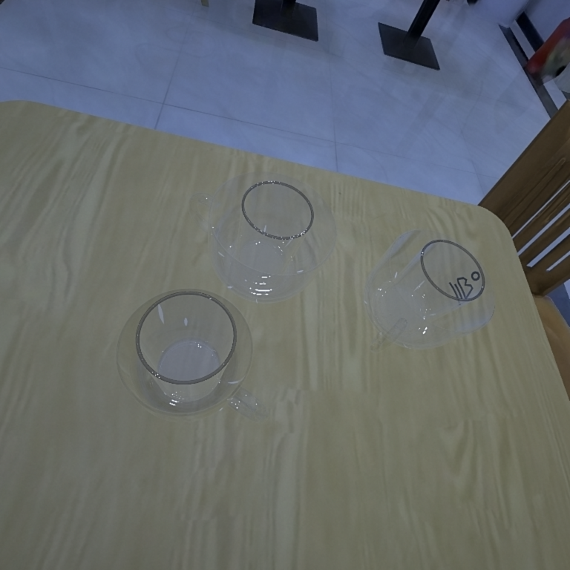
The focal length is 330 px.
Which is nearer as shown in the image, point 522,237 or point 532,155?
point 532,155

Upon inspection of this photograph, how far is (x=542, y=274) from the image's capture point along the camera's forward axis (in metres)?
0.823

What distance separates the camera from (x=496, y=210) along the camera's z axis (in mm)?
610

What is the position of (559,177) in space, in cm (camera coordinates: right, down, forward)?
(50.1, -19.7, 61.1)

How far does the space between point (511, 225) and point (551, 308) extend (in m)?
0.324

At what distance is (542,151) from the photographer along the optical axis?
20.71 inches

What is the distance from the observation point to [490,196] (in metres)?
0.618

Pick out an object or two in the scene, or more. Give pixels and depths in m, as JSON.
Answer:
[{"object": "small clear glass", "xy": [178, 346], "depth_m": 0.247}]

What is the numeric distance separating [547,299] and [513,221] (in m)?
0.328

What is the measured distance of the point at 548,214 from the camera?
685 mm

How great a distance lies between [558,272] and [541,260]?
67mm

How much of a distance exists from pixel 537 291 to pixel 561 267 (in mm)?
81

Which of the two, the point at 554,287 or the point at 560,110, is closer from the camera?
the point at 560,110

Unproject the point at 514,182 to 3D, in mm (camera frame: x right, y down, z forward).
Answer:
(390, -175, 568)

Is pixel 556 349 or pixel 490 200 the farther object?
pixel 556 349

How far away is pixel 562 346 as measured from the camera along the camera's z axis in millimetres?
806

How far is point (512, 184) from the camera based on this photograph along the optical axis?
0.572 meters

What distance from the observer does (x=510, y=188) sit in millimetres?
575
